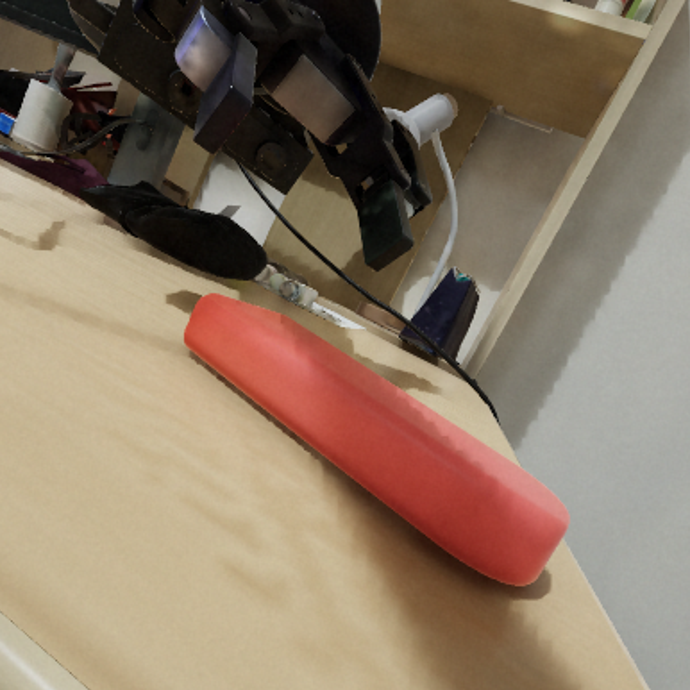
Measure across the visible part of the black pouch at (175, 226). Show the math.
True size ≈ 14.7 cm
Endpoints: (86, 203), (264, 250)
Size in pixels = √((264 - 86)² + (250 - 203)²) = 184 px
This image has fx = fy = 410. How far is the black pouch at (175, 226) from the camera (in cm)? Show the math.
Depth = focal length · true size / size in pixels = 410 · 14.7 / 184 = 32.8 cm
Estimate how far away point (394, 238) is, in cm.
16.7
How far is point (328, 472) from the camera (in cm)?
9.0
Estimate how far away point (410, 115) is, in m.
0.63
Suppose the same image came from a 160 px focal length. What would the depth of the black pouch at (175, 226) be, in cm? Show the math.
Depth = focal length · true size / size in pixels = 160 · 14.7 / 184 = 12.8 cm
